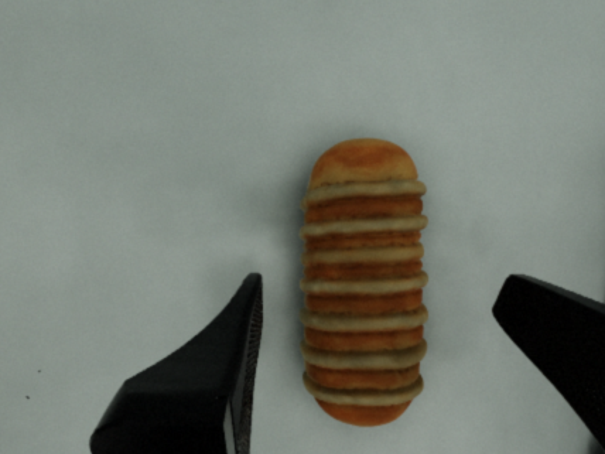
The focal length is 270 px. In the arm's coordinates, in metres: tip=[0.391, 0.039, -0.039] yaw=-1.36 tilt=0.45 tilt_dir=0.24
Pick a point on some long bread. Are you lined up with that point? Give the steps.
Long bread: at (363, 200)
Where the gripper would land: (373, 287)
Offset right in the picture ≈ -0.004 m
Offset up in the picture ≈ 0.041 m
Picture right, in the arm's axes = (cos(yaw), sin(yaw)) = (cos(-1.36), sin(-1.36)) = (0.209, -0.978)
Picture up, in the arm's axes = (-sin(yaw), cos(yaw)) = (0.978, 0.209)
Move = offset right × picture right + offset up × picture up = -0.004 × (0.209, -0.978) + 0.041 × (0.978, 0.209) = (0.039, 0.012) m
New position = tip + move = (0.391, 0.039) + (0.039, 0.012) = (0.430, 0.051) m
Distance to move = √(0.039² + 0.012²) = 0.041 m
Lined up (within 0.02 m)? 0.041 ≥ 0.02, so no
